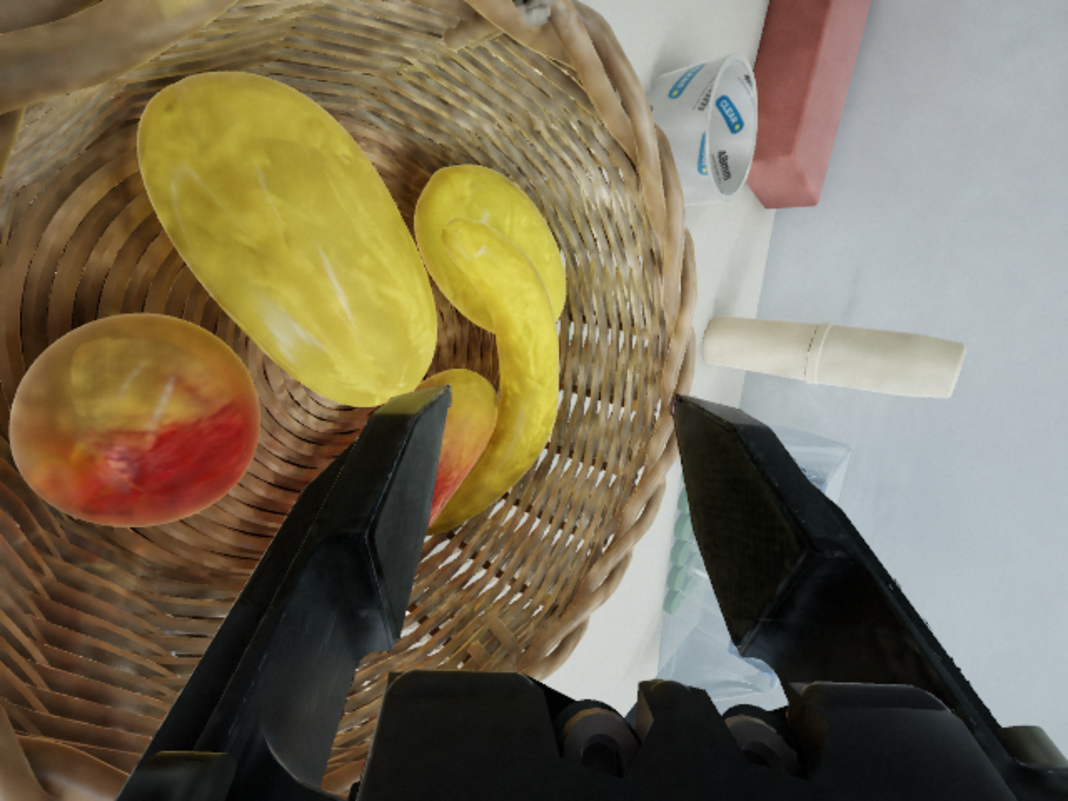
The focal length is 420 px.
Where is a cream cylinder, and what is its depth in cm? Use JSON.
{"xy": [786, 354], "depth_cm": 38.8}
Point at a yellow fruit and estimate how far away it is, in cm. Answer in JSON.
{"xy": [319, 312], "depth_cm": 10.8}
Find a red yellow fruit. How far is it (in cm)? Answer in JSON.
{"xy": [132, 384], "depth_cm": 8.8}
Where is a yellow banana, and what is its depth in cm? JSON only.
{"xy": [526, 428], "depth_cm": 17.9}
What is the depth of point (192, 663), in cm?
11.9
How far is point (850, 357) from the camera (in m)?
0.356
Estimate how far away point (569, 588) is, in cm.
16.1
